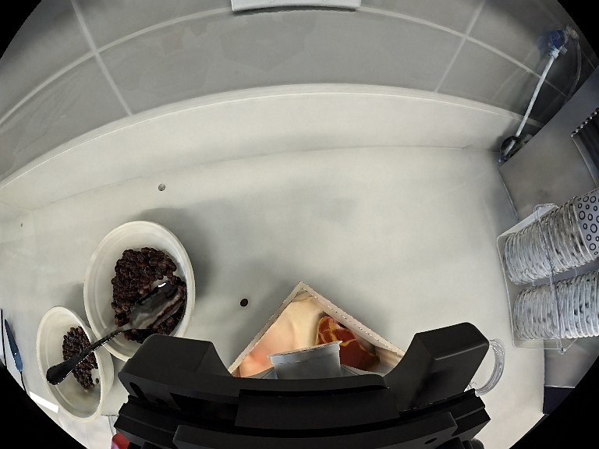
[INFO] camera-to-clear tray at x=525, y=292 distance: 0.222 m.
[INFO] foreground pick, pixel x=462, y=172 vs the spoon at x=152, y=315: The spoon at x=152, y=315.
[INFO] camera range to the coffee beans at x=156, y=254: 0.242 m.
